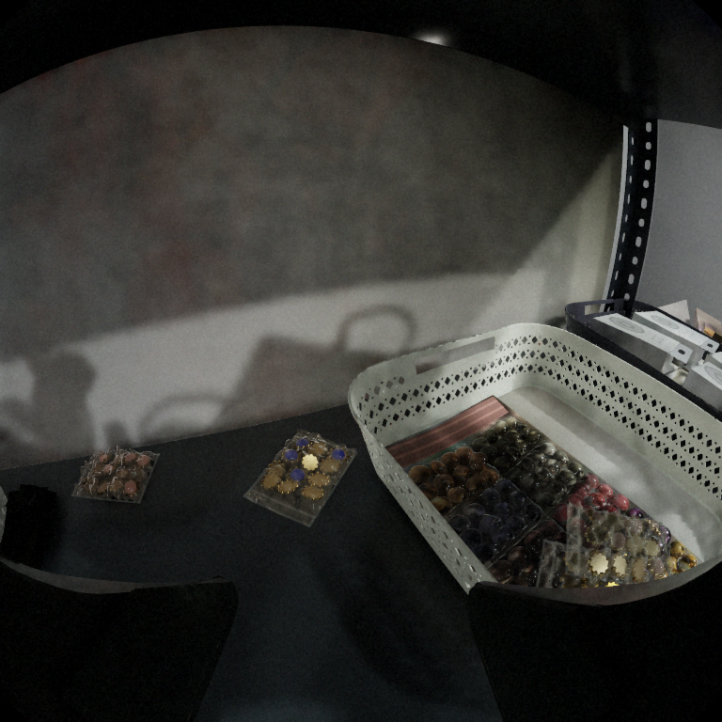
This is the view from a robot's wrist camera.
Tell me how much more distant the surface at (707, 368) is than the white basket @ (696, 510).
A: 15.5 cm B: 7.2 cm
B
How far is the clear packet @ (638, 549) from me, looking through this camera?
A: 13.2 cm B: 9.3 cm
A
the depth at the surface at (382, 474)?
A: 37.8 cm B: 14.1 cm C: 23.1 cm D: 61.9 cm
C
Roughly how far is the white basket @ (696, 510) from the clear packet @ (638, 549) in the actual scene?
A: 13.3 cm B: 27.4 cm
A
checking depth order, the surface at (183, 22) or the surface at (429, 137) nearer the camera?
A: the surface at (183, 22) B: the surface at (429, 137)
A
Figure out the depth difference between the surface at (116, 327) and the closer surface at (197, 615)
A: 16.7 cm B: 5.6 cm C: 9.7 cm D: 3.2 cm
A
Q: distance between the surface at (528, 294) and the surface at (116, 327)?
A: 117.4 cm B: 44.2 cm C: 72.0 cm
B
